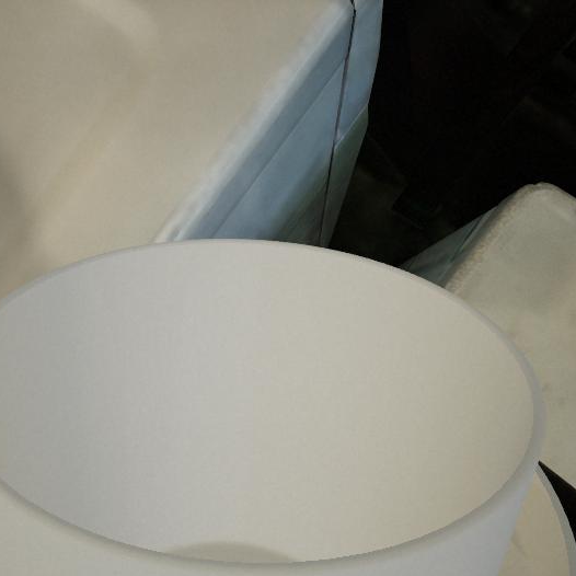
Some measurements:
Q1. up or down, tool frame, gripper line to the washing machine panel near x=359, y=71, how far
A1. 105 millimeters up

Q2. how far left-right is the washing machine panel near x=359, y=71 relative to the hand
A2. 62 millimeters to the right

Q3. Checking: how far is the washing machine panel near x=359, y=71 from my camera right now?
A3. 257 millimeters

